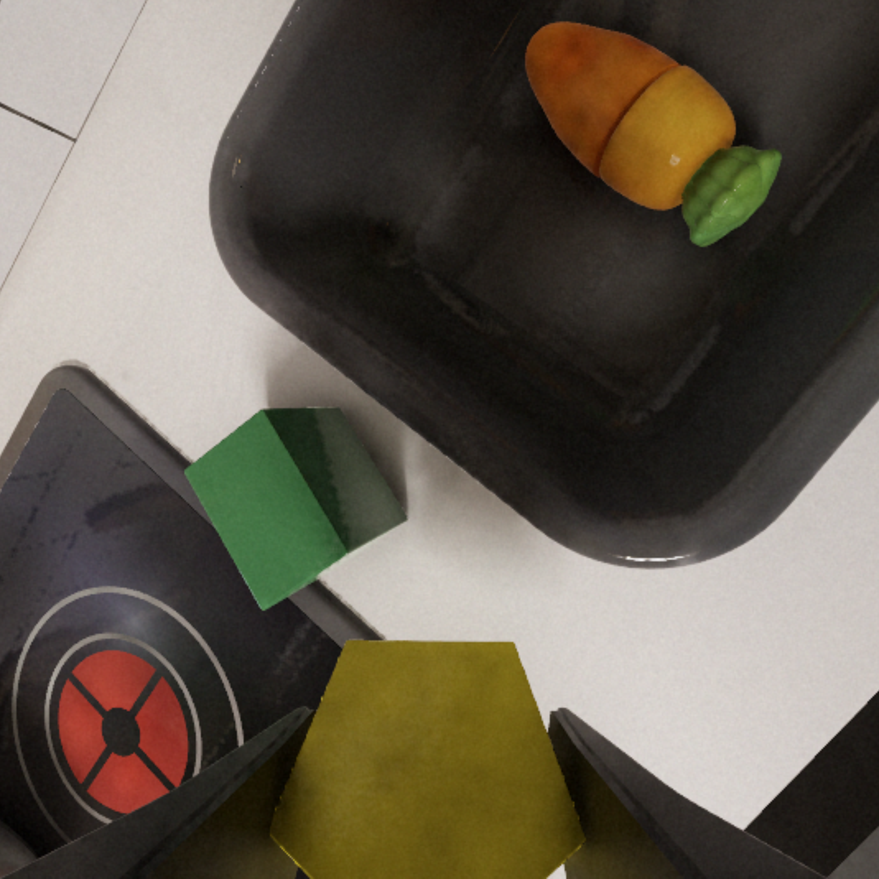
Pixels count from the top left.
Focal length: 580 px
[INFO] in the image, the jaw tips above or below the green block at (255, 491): below
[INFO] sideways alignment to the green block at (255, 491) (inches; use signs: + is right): -1.5
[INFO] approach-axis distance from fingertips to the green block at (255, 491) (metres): 0.045
